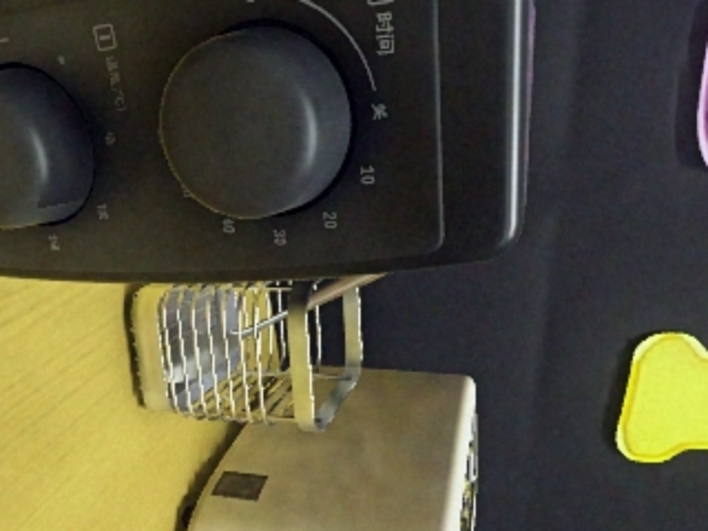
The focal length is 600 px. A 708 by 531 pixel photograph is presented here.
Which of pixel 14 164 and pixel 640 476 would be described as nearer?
pixel 14 164

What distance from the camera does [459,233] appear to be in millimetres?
124

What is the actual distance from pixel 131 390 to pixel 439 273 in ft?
1.243

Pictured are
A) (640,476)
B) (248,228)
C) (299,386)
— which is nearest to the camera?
(248,228)

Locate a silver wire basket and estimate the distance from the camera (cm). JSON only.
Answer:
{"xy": [215, 310], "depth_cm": 39.0}

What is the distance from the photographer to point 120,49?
12.9cm

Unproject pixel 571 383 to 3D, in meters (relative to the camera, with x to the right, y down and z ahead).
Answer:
(0.221, 0.126, 0.644)

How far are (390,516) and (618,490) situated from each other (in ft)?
1.534

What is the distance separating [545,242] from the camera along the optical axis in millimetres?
575

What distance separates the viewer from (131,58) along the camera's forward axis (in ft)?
0.424

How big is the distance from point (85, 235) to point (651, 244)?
0.515 m

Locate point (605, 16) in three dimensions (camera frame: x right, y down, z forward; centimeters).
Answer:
(18.2, -18.2, 48.7)

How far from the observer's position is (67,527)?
257 mm

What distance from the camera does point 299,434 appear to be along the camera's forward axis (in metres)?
0.404

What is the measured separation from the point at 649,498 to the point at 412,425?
42.6 cm

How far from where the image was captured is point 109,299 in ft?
0.962

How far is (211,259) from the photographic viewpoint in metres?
0.140

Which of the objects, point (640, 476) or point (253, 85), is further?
point (640, 476)
